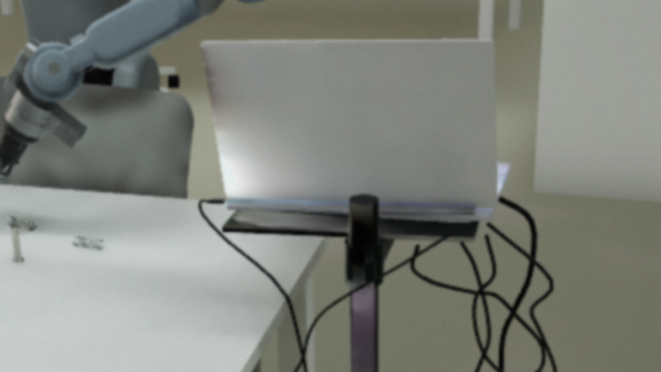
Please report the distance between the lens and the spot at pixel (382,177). 1.65 m.
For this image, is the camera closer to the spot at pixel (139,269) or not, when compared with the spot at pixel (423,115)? No.
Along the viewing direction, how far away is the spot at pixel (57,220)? 2.06 m.
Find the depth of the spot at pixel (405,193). 1.66 m.
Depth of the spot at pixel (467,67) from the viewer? 1.54 m.
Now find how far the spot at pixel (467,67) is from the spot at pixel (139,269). 0.62 m.
